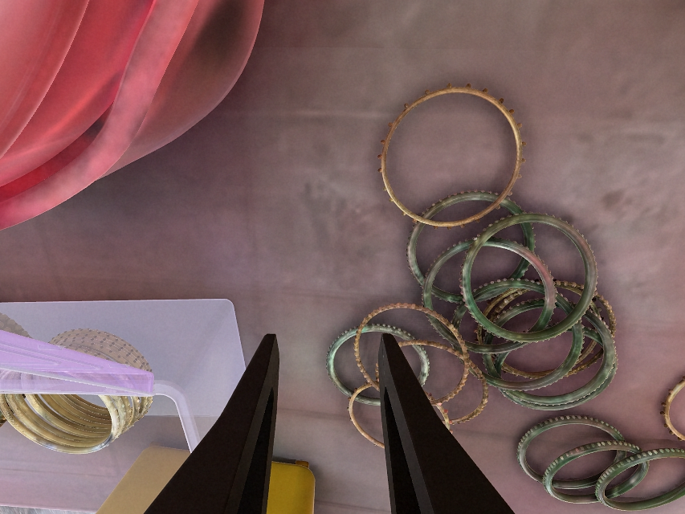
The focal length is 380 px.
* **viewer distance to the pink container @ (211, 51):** 3 in
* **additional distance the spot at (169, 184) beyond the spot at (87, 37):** 5 in
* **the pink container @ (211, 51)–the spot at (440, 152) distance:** 4 in
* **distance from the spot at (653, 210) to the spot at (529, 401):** 4 in
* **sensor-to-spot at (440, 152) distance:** 6 in
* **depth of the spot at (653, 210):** 6 in
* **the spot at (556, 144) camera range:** 6 in
